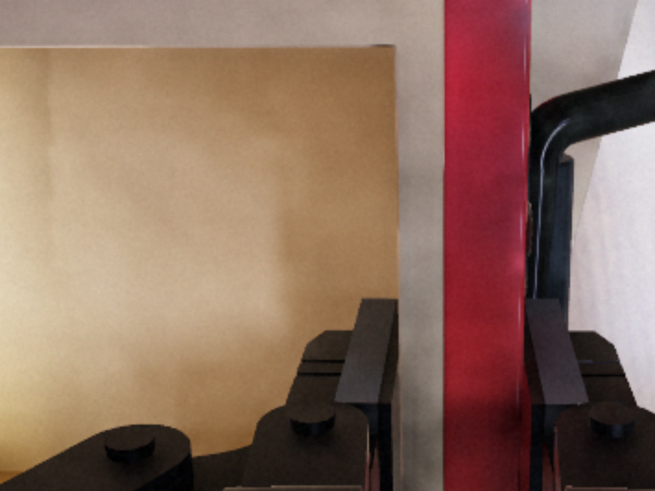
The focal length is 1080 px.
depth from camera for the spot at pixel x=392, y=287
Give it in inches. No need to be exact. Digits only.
9
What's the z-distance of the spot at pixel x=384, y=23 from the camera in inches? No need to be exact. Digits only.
5
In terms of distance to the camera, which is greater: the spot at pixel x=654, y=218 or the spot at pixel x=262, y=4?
spot at pixel x=654, y=218
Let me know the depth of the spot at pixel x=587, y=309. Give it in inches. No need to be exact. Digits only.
14
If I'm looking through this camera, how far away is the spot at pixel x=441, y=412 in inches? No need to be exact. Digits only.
5
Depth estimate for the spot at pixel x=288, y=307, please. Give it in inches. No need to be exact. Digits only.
9
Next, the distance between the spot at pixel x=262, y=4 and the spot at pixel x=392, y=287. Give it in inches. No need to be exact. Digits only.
4
